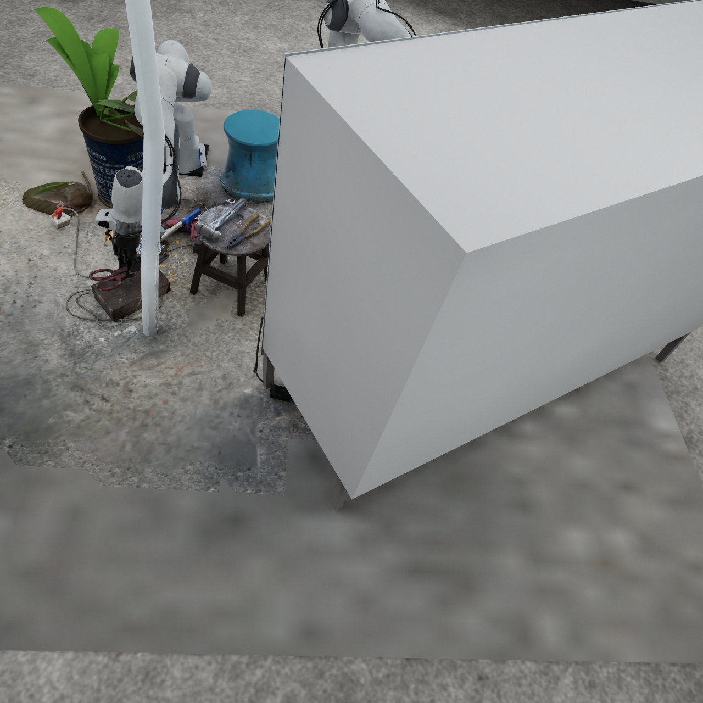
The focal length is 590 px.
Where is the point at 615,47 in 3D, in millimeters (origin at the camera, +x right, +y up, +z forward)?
(541, 623, 1199)

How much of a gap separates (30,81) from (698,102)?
2747 millimetres

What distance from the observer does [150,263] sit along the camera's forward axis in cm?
165.4

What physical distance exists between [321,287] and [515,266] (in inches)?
17.48

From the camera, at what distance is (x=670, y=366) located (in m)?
2.127

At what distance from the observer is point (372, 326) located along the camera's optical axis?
1.036m

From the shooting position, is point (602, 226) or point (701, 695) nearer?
point (602, 226)

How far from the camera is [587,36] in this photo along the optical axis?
1.214 m

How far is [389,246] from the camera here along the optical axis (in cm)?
90.0

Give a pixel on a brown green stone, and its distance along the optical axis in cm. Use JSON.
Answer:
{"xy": [64, 191], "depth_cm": 209.2}

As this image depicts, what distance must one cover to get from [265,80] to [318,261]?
2210 millimetres

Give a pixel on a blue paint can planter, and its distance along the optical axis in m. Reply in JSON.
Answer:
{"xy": [117, 125], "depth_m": 2.003}

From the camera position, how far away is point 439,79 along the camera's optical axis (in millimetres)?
1013

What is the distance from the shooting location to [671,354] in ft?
7.102

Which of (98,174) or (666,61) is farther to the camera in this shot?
(98,174)

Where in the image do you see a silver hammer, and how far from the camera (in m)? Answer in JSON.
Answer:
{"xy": [243, 203], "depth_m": 1.894}

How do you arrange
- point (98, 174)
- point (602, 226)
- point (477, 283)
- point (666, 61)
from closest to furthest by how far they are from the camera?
point (477, 283) < point (602, 226) < point (666, 61) < point (98, 174)

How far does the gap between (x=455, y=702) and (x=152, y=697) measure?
684 mm

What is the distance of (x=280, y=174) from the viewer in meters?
1.171

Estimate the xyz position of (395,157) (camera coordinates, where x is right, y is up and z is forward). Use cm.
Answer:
(6.4, 28.2, 85.1)

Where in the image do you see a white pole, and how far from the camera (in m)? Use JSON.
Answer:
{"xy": [141, 60], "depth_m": 1.248}
